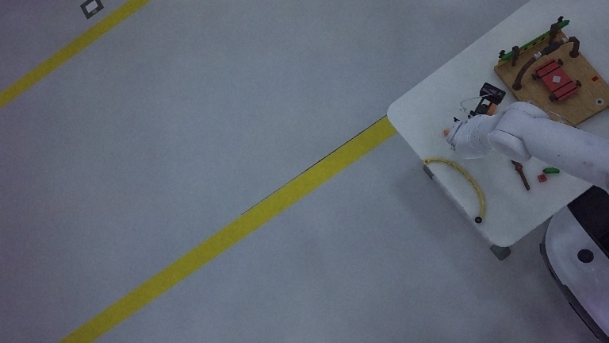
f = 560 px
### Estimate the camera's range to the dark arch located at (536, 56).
Around 1.64 metres.

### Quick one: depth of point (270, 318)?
Around 2.48 metres.

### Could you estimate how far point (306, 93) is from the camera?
Around 2.76 metres.

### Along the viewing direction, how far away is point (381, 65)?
Around 2.70 metres.

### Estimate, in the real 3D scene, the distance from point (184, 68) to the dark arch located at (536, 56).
Around 1.91 metres.

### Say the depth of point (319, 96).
Around 2.74 metres.

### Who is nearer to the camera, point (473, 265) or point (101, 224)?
Point (473, 265).

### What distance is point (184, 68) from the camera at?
Around 3.00 metres.

